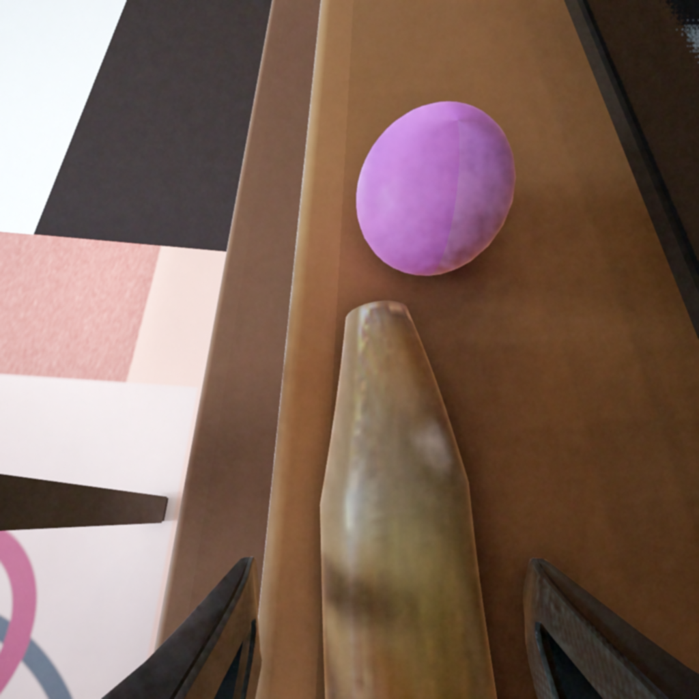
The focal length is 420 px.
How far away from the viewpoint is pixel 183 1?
1223 millimetres

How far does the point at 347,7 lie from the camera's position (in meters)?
0.20

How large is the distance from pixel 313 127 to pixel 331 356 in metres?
0.10

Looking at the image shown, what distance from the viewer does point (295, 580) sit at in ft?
0.36

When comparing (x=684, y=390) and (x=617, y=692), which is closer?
(x=617, y=692)

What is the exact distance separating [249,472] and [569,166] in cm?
23.4

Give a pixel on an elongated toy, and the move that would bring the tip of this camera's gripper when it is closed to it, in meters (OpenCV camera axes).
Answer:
(379, 596), offset (-0.003, -0.004, -0.012)

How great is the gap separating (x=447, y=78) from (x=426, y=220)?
11.9 cm

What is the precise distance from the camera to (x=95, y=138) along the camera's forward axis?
3.302ft

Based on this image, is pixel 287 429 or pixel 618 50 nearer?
pixel 287 429

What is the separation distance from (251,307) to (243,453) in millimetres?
104

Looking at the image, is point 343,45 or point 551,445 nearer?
point 551,445

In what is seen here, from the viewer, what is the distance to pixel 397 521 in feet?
0.29

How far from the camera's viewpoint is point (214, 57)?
1148 millimetres

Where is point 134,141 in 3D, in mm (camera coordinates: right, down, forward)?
(-524, -506, 1014)

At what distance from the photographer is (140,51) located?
3.708 ft

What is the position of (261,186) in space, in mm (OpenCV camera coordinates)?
(-72, -134, 343)

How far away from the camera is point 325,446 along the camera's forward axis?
0.12 m
